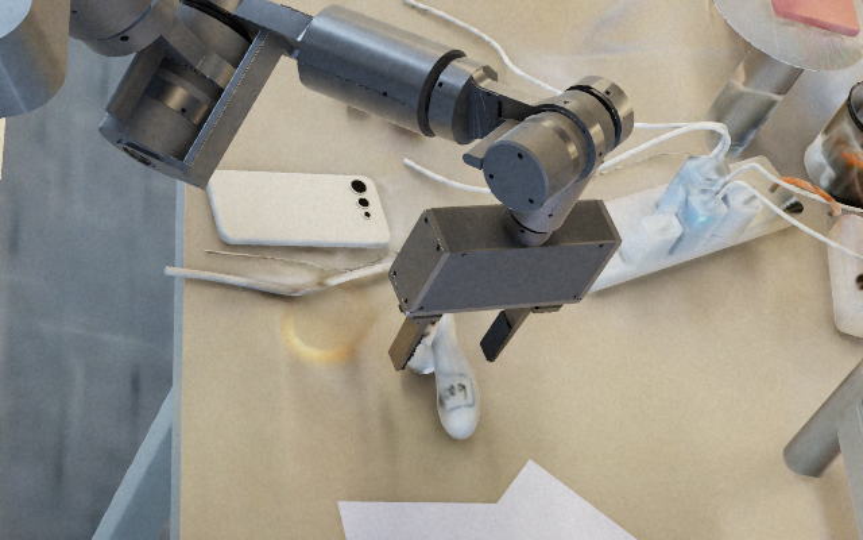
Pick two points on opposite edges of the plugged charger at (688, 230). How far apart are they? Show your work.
Actual span: about 6.9 cm
Edge pixels: (670, 255), (714, 195)
Span in the image = sqrt((714 - 670)^2 + (255 - 195)^2) = 74 px
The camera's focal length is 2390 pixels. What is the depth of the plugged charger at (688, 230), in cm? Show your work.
Depth = focal length * actual span / span in the image = 2390 * 6.9 / 74 = 222.9 cm
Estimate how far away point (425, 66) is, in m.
1.759
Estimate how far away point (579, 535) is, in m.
1.970
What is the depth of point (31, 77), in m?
0.948
